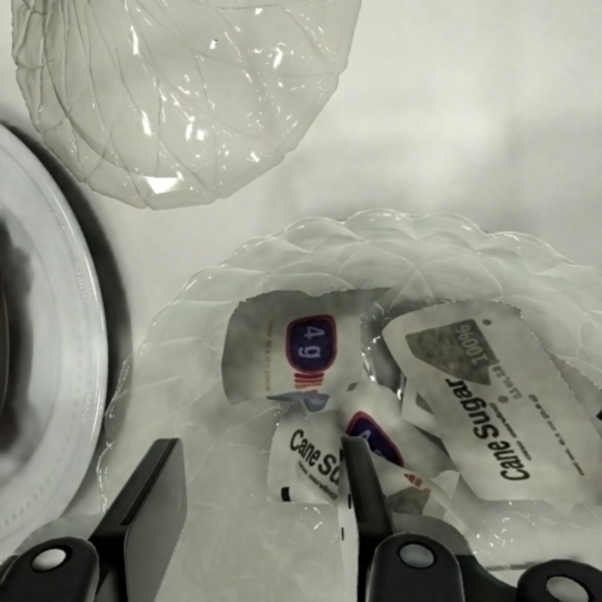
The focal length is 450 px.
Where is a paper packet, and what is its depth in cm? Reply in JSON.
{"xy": [273, 326], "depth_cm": 11.2}
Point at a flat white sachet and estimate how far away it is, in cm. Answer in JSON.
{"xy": [544, 424], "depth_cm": 10.3}
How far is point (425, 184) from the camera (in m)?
0.131
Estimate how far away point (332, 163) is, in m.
0.139
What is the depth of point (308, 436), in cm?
13.1
